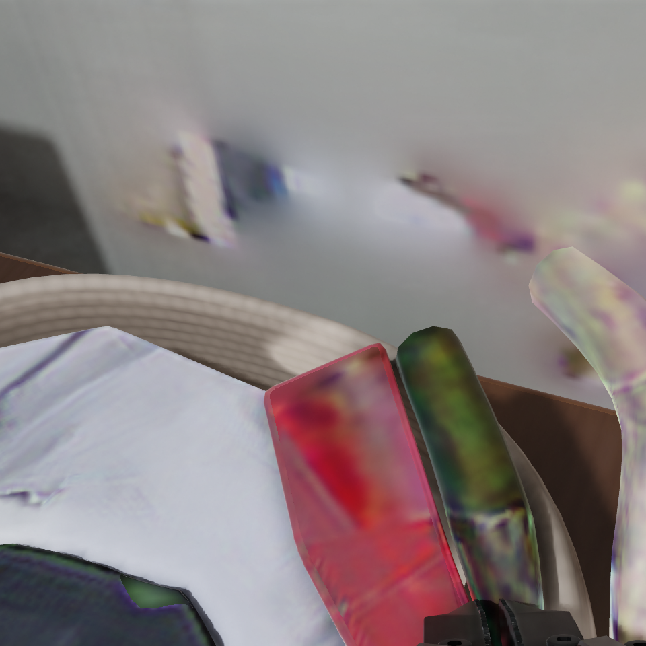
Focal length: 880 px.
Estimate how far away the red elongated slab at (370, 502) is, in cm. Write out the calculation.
Real span ≈ 4.0 cm
Edge pixels: (291, 528), (429, 483)
Apparent span = √((429 - 291)² + (528 - 483)²) = 145 px
Distance from the camera = focal length · real span / apparent span = 880 · 4.0 / 145 = 24.3 cm
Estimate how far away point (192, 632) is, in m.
0.226
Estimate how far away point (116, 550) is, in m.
0.246
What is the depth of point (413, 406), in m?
0.269
